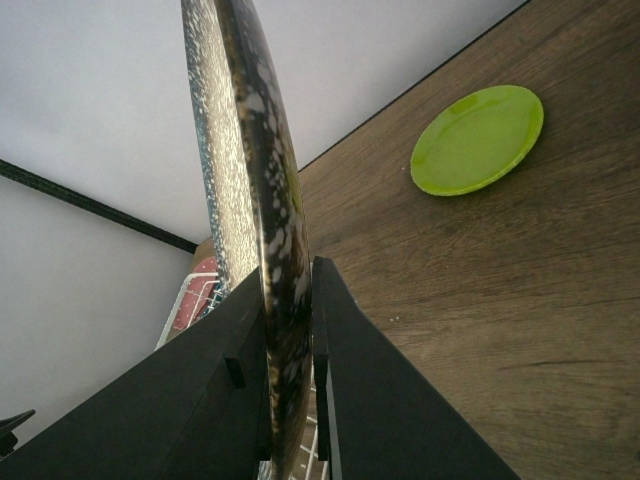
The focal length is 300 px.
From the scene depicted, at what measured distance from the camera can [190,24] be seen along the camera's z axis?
0.615 feet

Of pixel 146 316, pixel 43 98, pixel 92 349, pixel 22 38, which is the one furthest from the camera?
pixel 146 316

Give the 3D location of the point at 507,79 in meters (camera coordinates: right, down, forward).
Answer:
(0.237, -0.203, 0.377)

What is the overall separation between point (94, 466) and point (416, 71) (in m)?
0.629

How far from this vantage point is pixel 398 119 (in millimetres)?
509

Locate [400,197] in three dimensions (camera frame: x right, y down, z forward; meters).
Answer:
(0.115, -0.061, 0.428)

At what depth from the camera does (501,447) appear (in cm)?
23.3

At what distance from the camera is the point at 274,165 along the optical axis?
0.199 feet

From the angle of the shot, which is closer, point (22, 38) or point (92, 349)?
point (22, 38)

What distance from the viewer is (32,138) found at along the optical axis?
718 mm

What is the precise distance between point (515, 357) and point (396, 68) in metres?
0.492

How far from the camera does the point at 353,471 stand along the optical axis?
0.030 metres

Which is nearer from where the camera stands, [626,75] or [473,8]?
[626,75]

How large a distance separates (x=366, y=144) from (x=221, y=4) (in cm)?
51.5

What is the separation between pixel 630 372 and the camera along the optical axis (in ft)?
0.659

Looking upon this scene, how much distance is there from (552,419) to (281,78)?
1.972 feet

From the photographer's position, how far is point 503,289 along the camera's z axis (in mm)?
279
